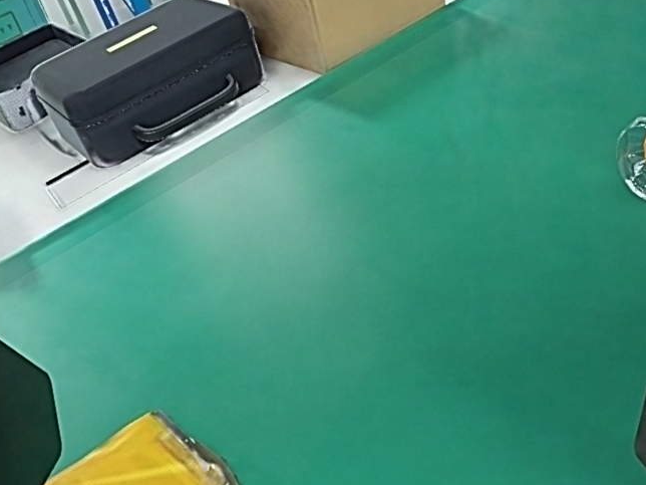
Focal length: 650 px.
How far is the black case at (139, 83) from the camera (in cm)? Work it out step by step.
Physical span: about 28.3 cm
Edges: (55, 126), (252, 27)
Span in pixels = sqrt((252 - 55)^2 + (126 - 27)^2) = 220 px
Distance from the camera = focal length * physical span / span in pixels = 650 * 28.3 / 220 = 83.6 cm
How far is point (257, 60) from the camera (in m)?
0.85
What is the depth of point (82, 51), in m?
0.86
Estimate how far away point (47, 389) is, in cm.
8.0
